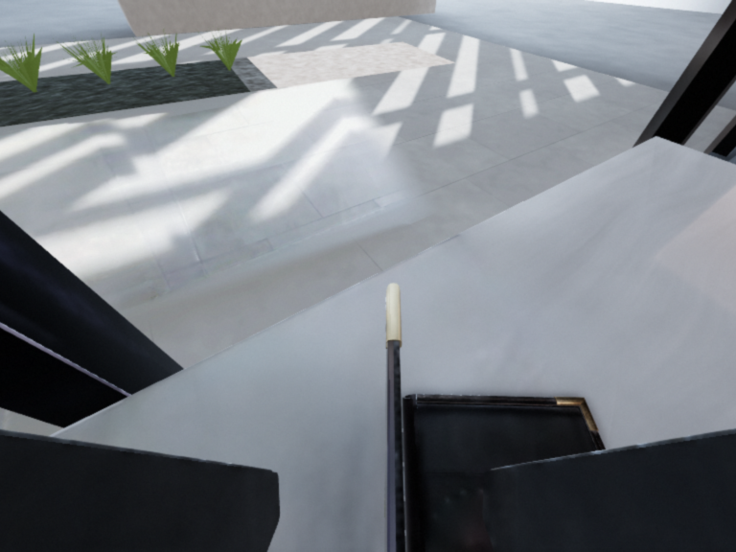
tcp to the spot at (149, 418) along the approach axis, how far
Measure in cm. 15.4 cm.
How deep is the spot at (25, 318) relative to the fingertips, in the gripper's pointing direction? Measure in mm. 125 mm.
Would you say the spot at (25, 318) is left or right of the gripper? Left.
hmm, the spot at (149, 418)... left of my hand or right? Left.
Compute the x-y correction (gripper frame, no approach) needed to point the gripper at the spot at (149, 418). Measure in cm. 18.4 cm left, 7.8 cm down.
